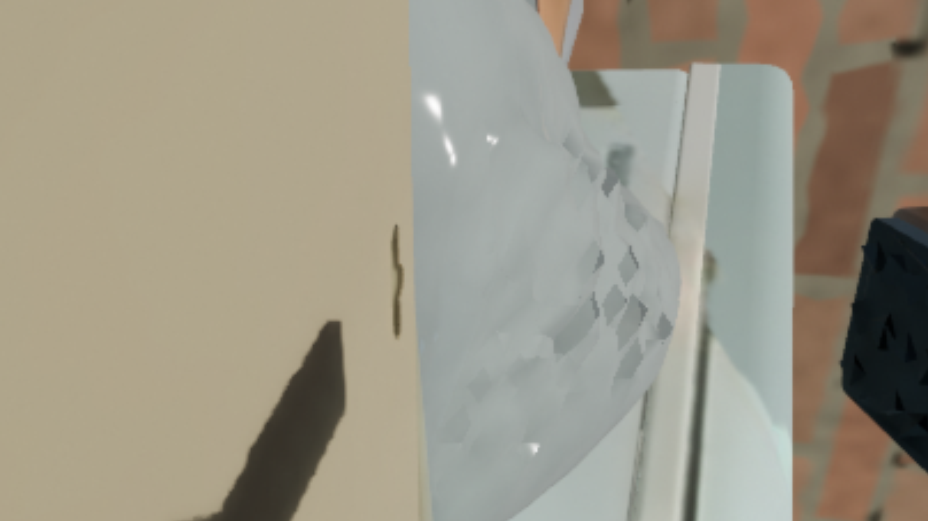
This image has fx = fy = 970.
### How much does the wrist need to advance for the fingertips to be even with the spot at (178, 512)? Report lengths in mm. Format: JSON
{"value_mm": 22}

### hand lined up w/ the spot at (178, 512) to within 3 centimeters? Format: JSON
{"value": false}

